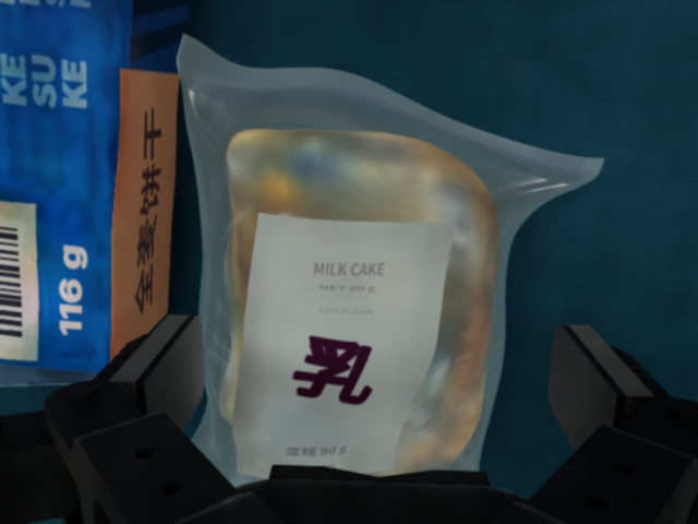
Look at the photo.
The spot at pixel [170, 194] appears at a camera distance of 0.180 meters.
The spot at pixel [335, 287] has a depth from the camera of 0.136 meters.
As far as I can tell, the spot at pixel [443, 486] is 0.082 meters from the camera.
In camera coordinates, the spot at pixel [125, 142] has a depth of 0.139 meters.
Comparing the spot at pixel [28, 505] with the spot at pixel [63, 263], the nearer to the camera is the spot at pixel [28, 505].
Straight-line distance, the spot at pixel [443, 486] to the spot at pixel [28, 505]: 0.068 meters.
